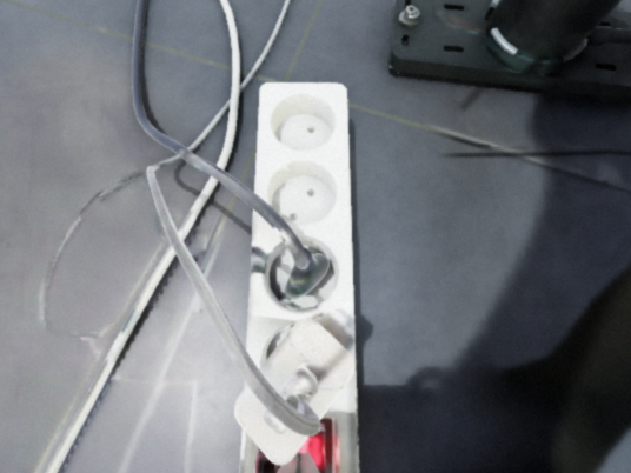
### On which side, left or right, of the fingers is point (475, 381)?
Right.

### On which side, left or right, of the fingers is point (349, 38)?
Right.

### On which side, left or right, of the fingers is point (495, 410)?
Right.

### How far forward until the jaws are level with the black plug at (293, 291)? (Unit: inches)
1.0 inches.

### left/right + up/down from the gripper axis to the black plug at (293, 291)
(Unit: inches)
Left by 0.1 inches; up by 2.9 inches.

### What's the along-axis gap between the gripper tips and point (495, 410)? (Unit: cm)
4.7 centimetres.

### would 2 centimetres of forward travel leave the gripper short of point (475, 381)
Yes.

